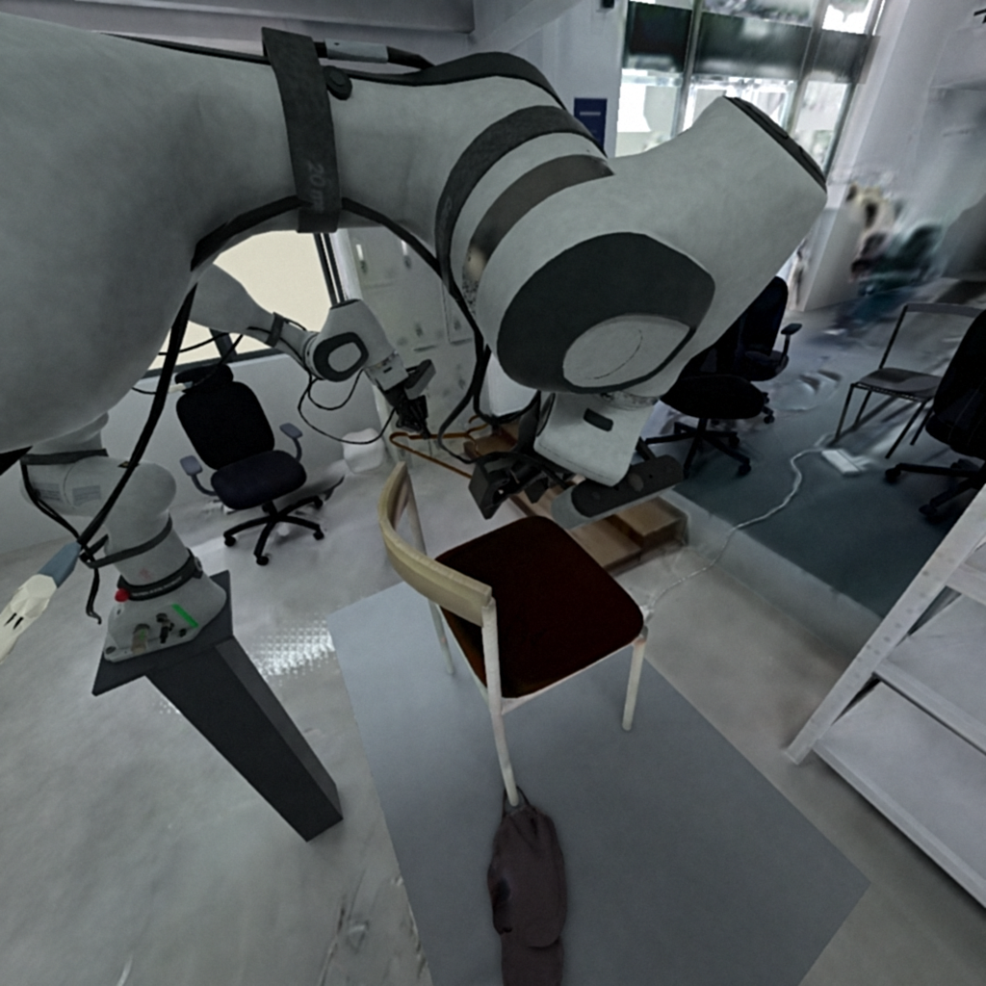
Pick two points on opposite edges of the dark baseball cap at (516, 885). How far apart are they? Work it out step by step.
Actual size ≈ 14.6 cm
Opposite edges: (488, 885), (565, 885)
Size in pixels = 565 - 488 = 77 px
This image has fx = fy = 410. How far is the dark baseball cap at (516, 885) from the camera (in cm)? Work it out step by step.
Distance = focal length * actual size / size in pixels = 410 * 14.6 / 77 = 77.7 cm
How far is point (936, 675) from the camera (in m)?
1.142
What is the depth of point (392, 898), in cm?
132.5
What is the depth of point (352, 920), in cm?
129.1
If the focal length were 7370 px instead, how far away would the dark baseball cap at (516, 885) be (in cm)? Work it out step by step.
Distance = focal length * actual size / size in pixels = 7370 * 14.6 / 77 = 1397.4 cm
